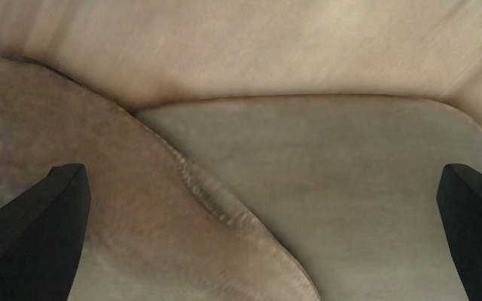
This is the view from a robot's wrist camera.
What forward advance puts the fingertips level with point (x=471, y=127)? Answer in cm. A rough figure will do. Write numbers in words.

five centimetres

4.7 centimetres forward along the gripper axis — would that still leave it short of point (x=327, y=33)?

yep

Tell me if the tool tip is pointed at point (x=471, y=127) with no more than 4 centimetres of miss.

nope

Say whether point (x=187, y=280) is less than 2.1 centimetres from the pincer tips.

nope

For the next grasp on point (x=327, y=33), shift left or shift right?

right

